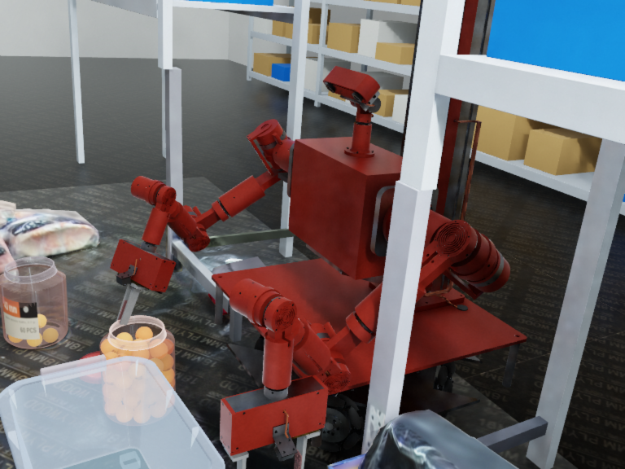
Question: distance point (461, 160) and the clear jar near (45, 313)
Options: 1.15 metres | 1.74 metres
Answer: 1.15 metres

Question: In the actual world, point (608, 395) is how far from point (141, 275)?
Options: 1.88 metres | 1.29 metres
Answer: 1.29 metres

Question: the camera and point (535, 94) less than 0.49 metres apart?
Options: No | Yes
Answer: No

